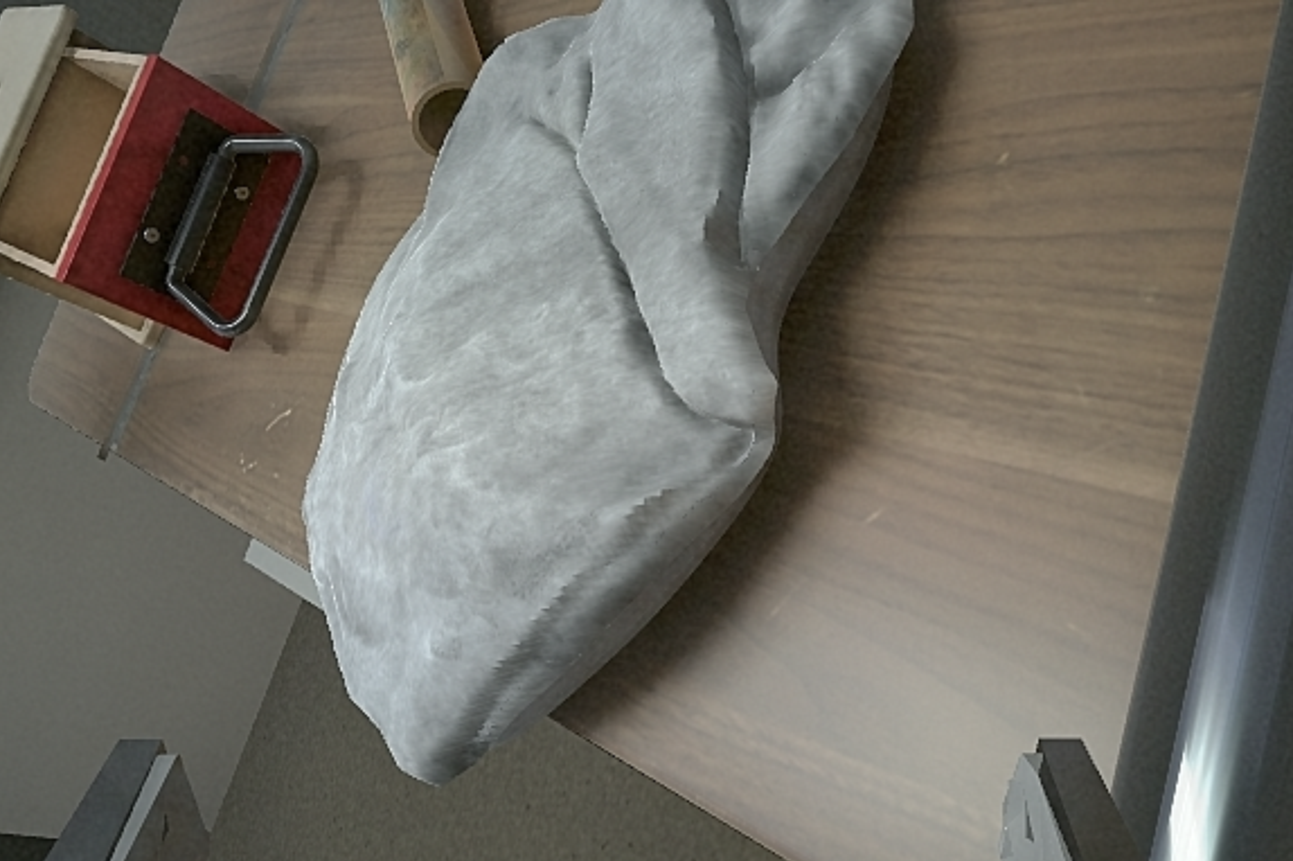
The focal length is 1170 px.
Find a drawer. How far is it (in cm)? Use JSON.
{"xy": [163, 210], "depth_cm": 56.7}
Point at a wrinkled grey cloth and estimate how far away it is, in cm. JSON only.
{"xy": [627, 188], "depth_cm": 33.5}
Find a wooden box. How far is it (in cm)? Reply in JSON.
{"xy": [21, 75], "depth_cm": 62.3}
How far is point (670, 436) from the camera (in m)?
0.307
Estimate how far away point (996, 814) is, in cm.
25.8
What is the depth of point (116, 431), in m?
0.695
